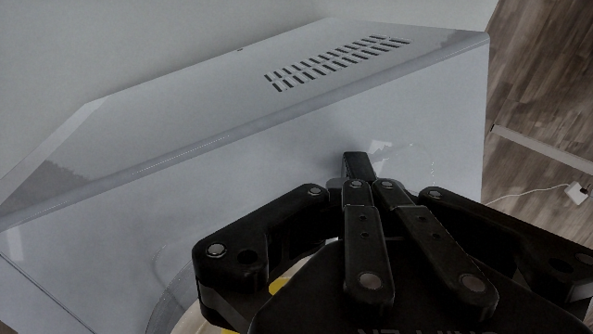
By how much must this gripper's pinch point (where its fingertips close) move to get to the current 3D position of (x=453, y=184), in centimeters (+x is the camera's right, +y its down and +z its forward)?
(7.5, 1.2, 3.4)

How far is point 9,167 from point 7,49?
13.9 centimetres

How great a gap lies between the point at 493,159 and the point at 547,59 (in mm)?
540

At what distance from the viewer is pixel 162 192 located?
0.496 ft

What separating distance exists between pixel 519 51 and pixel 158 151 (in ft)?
5.78

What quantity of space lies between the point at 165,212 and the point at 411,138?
14.4cm

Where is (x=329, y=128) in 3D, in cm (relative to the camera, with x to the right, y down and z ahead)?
(1.7, -2.0, 16.1)

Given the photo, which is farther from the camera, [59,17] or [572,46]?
[572,46]

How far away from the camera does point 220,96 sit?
20.4 centimetres

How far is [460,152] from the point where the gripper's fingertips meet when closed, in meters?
0.08

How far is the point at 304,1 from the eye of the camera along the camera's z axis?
0.37 metres

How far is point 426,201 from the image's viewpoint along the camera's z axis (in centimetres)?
11.9

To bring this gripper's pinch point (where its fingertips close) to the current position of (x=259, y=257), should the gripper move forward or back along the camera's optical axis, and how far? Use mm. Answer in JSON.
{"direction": "back", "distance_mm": 86}

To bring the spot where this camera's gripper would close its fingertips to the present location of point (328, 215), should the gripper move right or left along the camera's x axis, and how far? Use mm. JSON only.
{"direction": "left", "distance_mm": 19}

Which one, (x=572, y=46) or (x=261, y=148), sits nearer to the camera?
(x=261, y=148)

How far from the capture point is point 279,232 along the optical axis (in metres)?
0.11

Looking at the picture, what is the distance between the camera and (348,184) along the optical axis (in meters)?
0.13

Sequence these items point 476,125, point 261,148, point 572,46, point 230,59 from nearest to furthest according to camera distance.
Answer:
point 261,148 → point 476,125 → point 230,59 → point 572,46

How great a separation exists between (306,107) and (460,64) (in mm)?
89

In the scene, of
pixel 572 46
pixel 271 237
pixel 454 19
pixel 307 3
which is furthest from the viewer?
pixel 572 46

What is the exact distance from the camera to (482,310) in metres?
0.07

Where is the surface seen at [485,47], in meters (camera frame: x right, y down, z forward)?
(0.103, -0.065, 0.165)

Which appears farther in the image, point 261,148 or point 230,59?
point 230,59

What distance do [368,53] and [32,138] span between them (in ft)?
1.29

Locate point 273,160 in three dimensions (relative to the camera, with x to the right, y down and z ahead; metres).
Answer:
(-0.012, -0.003, 0.160)

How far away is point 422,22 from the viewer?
16.59 inches

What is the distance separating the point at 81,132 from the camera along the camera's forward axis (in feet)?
0.76
